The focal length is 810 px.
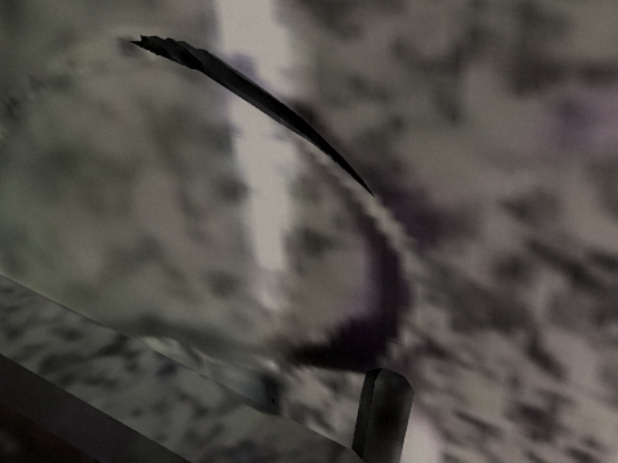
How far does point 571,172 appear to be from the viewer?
0.404 ft

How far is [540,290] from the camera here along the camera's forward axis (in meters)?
0.138

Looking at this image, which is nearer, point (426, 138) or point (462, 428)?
point (426, 138)

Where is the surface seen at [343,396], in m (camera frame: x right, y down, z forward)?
(0.008, 0.038, 0.188)

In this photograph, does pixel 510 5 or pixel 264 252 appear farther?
pixel 264 252

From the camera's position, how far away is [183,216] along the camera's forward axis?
7.45 inches

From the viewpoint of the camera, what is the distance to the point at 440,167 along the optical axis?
0.138 meters

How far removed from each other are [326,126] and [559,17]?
0.050 m

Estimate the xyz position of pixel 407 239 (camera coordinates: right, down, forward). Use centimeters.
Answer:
(1.8, 0.2, 15.1)

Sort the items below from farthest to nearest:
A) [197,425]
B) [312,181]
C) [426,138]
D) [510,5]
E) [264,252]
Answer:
[197,425]
[264,252]
[312,181]
[426,138]
[510,5]

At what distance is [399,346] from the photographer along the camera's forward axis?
167 millimetres

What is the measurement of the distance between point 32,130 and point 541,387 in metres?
0.139

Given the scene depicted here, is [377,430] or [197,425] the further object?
[197,425]

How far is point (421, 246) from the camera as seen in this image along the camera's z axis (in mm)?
149

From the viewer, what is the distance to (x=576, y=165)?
12.2 cm

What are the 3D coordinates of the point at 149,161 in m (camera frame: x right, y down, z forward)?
(-0.036, -0.016, 0.186)

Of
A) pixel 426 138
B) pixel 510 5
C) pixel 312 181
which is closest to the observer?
pixel 510 5

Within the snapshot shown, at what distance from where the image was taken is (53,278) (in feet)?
0.799

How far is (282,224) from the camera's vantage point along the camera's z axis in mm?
170

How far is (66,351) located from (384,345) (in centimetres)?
10.4

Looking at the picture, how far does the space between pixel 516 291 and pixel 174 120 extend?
0.080 metres

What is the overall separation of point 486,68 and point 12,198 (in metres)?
0.157

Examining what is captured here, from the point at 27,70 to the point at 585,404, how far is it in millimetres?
145
